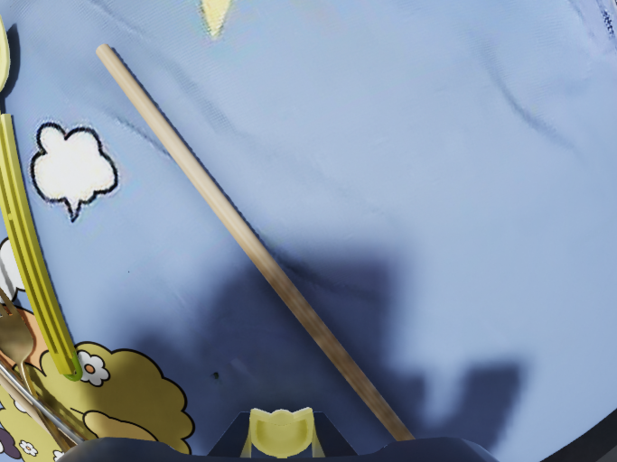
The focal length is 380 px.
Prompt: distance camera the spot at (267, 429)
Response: about 12.7 cm

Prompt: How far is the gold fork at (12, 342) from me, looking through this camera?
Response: about 12.1 cm

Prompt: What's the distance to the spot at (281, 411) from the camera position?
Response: about 11.9 cm

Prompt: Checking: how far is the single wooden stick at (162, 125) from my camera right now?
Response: about 10.3 cm

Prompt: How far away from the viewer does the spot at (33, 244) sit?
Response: about 10.9 cm

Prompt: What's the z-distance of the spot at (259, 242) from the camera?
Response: about 11.6 cm

